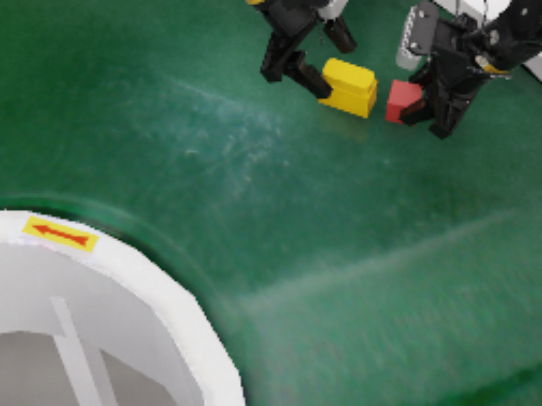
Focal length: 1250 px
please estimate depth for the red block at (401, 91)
about 1.46 m
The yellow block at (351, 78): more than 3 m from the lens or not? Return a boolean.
false
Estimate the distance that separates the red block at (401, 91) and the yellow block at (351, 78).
about 0.06 m
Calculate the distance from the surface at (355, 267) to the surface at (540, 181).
about 0.24 m
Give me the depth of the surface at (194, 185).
about 1.44 m
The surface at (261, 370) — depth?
about 1.32 m
